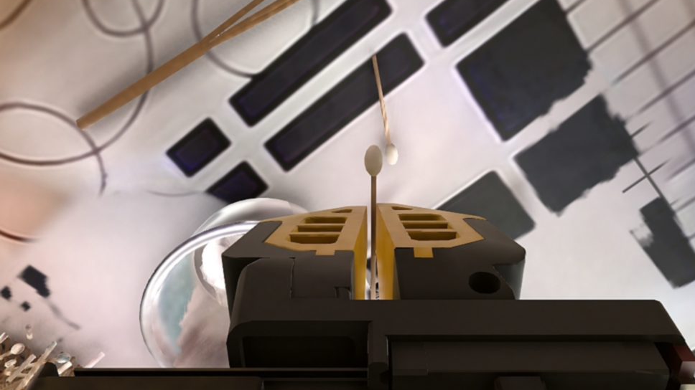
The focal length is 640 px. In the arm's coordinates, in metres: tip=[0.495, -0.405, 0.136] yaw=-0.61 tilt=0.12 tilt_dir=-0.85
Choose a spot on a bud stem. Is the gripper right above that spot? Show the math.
Bud stem: at (393, 158)
Where the gripper would land: (352, 131)
Offset right in the picture ≈ 0.015 m
Offset up in the picture ≈ -0.009 m
Picture right, in the arm's axes = (cos(yaw), sin(yaw)) = (cos(-0.61), sin(-0.61)) = (0.820, -0.573)
Picture up, in the arm's axes = (-sin(yaw), cos(yaw)) = (0.573, 0.820)
Move = offset right × picture right + offset up × picture up = 0.015 × (0.820, -0.573) + (-0.009) × (0.573, 0.820) = (0.007, -0.016) m
Target = tip + move = (0.495, -0.405) + (0.007, -0.016) = (0.502, -0.421) m
Length of the move = √(0.007² + (-0.016)²) = 0.017 m
Lined up (within 0.02 m)? 0.017 < 0.02, so yes
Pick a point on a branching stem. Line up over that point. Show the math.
Branching stem: at (179, 59)
Where the gripper would land: (352, 131)
Offset right in the picture ≈ -0.060 m
Offset up in the picture ≈ 0.033 m
Picture right, in the arm's axes = (cos(yaw), sin(yaw)) = (cos(-0.61), sin(-0.61)) = (0.820, -0.573)
Picture up, in the arm's axes = (-sin(yaw), cos(yaw)) = (0.573, 0.820)
Move = offset right × picture right + offset up × picture up = -0.060 × (0.820, -0.573) + 0.033 × (0.573, 0.820) = (-0.030, 0.061) m
Target = tip + move = (0.495, -0.405) + (-0.030, 0.061) = (0.465, -0.344) m
Length of the move = √((-0.030)² + 0.061²) = 0.068 m
Already lined up (within 0.02 m)? 0.068 ≥ 0.02, so no
